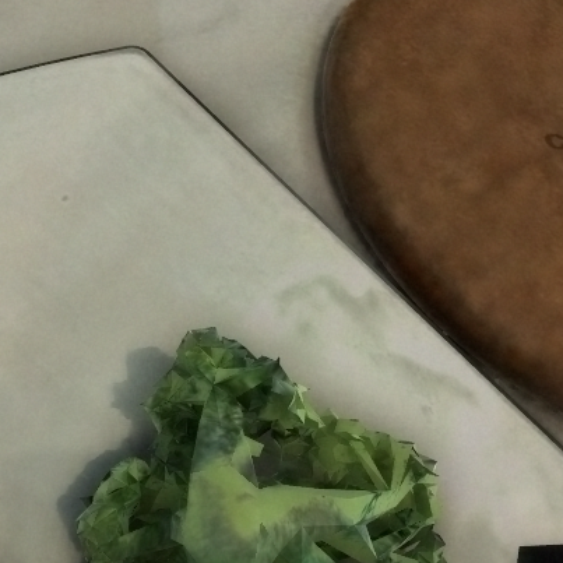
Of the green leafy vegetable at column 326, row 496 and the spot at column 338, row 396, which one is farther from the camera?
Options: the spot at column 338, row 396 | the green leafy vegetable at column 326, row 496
the spot at column 338, row 396

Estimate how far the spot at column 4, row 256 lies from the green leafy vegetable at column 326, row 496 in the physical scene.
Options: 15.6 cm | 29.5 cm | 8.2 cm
8.2 cm

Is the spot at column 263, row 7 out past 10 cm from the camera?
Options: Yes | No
Yes

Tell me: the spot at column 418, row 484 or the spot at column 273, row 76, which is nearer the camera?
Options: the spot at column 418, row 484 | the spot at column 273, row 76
the spot at column 418, row 484

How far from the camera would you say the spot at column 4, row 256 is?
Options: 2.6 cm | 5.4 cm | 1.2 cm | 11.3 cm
11.3 cm

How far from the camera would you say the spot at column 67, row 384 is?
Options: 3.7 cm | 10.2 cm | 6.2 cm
10.2 cm

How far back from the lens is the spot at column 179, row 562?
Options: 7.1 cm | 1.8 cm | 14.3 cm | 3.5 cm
7.1 cm

